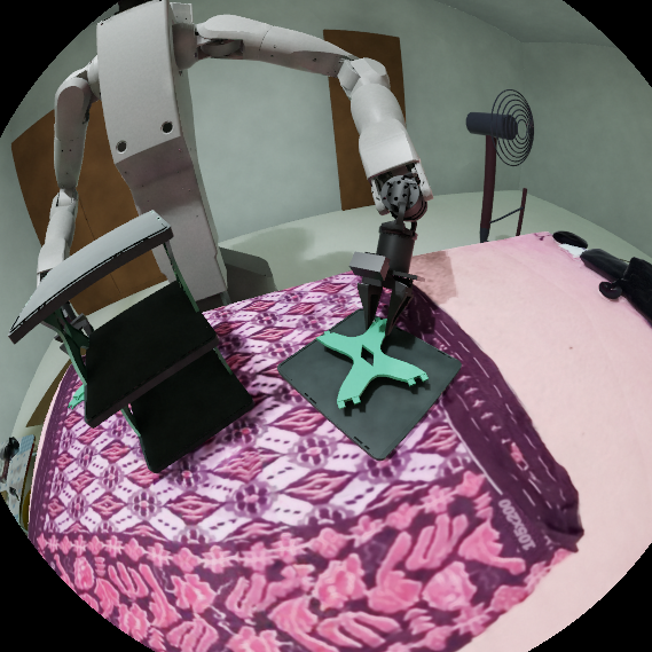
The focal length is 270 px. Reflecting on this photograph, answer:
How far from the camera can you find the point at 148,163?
0.45m

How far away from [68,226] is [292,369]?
2.703ft

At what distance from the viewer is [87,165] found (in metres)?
1.13

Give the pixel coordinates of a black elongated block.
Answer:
[618,267]

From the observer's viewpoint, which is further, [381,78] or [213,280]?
[213,280]

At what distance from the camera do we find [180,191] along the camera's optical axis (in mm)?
552

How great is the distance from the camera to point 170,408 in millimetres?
377

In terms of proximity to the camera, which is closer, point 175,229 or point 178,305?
point 178,305

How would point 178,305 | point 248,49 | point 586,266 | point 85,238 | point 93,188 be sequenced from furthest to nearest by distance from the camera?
1. point 85,238
2. point 93,188
3. point 586,266
4. point 248,49
5. point 178,305

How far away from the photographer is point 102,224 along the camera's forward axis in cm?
145.3

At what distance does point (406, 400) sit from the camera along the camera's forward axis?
0.35m

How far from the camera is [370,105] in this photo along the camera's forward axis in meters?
0.38

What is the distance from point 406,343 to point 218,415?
32.0 cm

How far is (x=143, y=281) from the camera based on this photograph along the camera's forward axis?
6.155ft

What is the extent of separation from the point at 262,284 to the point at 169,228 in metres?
0.80

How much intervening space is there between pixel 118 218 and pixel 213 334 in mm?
2078

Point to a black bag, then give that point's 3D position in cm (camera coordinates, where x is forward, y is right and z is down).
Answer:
(634, 285), at (37.2, 87.7, -10.2)

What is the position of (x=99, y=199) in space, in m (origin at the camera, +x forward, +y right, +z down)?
(1.335, -1.753, -0.923)

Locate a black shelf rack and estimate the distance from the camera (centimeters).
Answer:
(195, 392), 40.0 centimeters

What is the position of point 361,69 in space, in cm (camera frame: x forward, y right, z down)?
(40.1, 7.1, -58.9)
